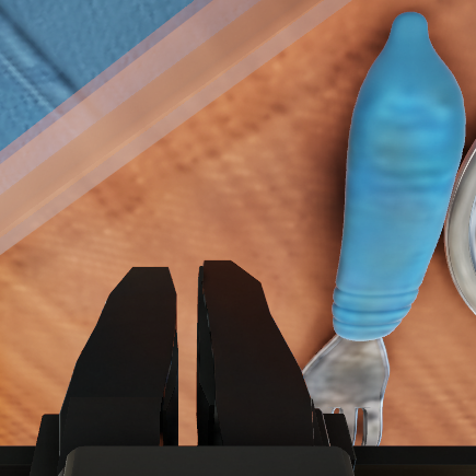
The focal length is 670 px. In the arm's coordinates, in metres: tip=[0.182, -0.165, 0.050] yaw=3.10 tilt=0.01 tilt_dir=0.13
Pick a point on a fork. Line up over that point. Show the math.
Fork: at (390, 263)
Where the gripper would land: (186, 222)
Gap right in the image ≈ 0.046 m
Gap up in the image ≈ 0.001 m
Image right, in the arm's axes = (cos(yaw), sin(yaw)) = (cos(3.10), sin(3.10)) = (-0.999, 0.042)
Image up, in the arm's axes = (-sin(yaw), cos(yaw)) = (-0.042, -0.999)
Move = gap right × image right + gap up × image up = 0.046 × (-0.999, 0.042) + 0.001 × (-0.042, -0.999) = (-0.046, 0.001) m
Target = tip + move = (0.182, -0.165) + (-0.046, 0.001) = (0.136, -0.164) m
Distance to move = √((-0.046)² + 0.001²) = 0.046 m
Lined up before moving (within 0.02 m)? 0.046 ≥ 0.02, so no
